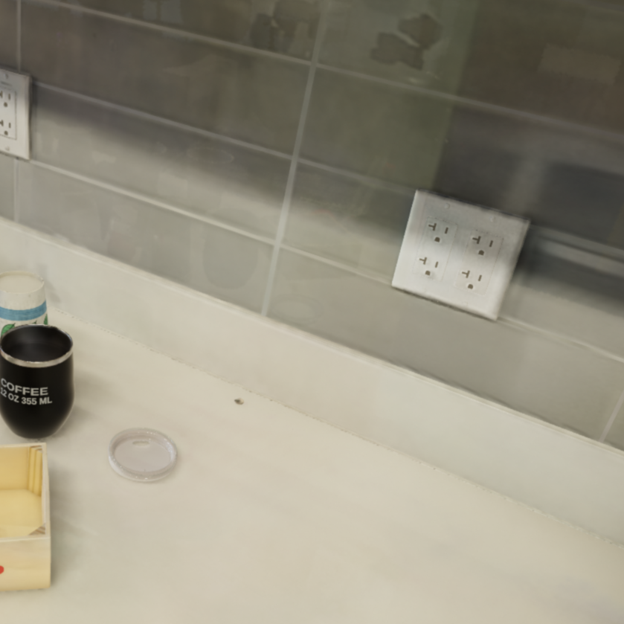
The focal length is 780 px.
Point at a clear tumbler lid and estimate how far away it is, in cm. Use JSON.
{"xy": [150, 456], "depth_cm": 88.8}
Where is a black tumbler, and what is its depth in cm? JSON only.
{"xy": [36, 377], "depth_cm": 83.5}
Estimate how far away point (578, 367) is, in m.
0.82
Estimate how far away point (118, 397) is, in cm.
98.6
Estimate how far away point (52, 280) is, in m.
1.14
